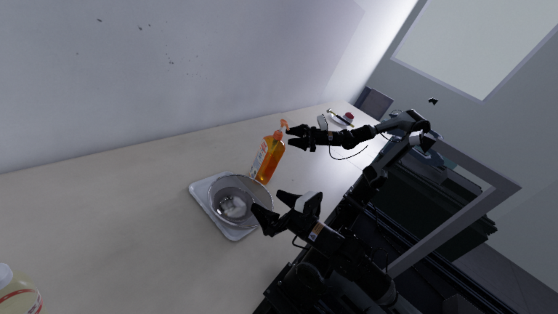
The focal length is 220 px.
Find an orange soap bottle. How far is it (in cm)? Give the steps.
Location: (259, 172)
Edge pixels: (260, 145), (281, 156)
Size in the image = √((281 - 260)² + (156 - 145)²) = 24 px
True size ≈ 9.5 cm
Distance from the camera = focal length × true size / size in the image = 220 × 9.5 / 24 = 87.1 cm
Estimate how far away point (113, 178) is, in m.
0.682
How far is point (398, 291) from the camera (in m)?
0.761
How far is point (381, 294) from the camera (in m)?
0.419
